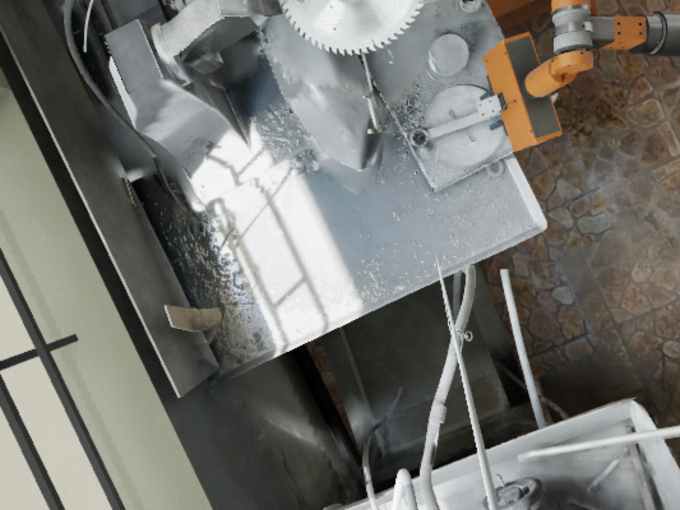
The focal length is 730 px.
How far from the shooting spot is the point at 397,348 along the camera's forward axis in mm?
1863

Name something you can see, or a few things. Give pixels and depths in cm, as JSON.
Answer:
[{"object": "large grey disc", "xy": [473, 144], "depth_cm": 126.6}, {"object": "small grey disc", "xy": [452, 52], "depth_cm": 123.0}, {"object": "circular saw blade", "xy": [337, 31], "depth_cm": 101.7}, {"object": "hose", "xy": [450, 364], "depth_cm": 102.3}]

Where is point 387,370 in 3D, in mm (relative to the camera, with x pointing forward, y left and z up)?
(1869, -121, -295)

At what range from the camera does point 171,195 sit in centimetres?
132.1

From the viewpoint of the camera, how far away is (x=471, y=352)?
184.0 centimetres

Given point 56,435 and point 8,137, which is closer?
point 8,137

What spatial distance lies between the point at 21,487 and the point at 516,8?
199.6cm

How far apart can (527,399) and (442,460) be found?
0.258m

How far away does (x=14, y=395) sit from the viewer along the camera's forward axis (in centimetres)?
223.5

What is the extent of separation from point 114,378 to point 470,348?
968mm

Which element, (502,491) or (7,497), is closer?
(502,491)

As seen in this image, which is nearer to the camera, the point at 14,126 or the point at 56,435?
the point at 14,126

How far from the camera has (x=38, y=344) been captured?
41.08 inches

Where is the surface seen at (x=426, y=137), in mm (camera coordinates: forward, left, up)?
(1266, -150, 204)

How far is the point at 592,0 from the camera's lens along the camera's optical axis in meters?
0.947

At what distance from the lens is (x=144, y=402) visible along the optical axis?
45.61 inches

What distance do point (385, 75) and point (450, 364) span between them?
21.32 inches

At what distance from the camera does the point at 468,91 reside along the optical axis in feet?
4.129
